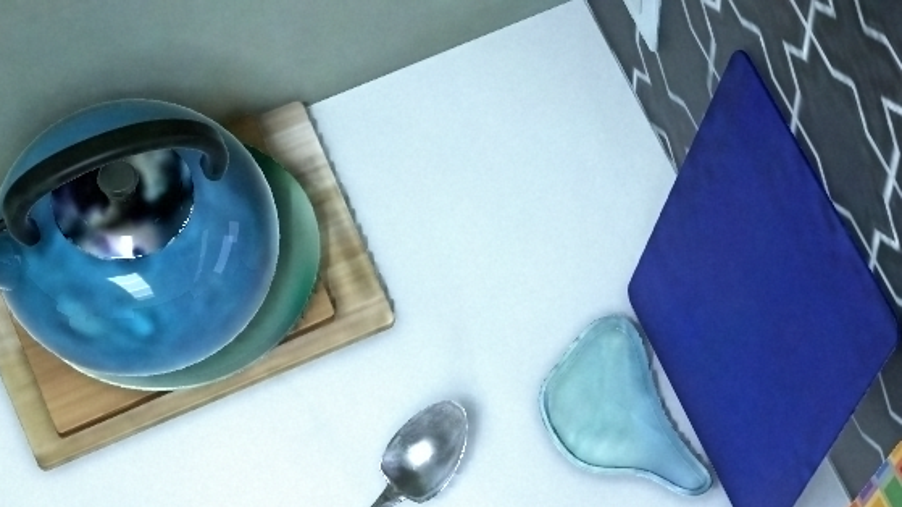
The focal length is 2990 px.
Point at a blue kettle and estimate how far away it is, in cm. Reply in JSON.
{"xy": [231, 226], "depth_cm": 207.3}
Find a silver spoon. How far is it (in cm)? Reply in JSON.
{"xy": [413, 469], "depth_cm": 214.4}
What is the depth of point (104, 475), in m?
2.156
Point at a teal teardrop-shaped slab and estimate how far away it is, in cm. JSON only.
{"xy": [584, 398], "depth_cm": 215.6}
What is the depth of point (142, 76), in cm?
214.3
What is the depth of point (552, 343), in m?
2.181
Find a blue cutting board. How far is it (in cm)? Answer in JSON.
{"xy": [714, 297], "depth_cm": 206.0}
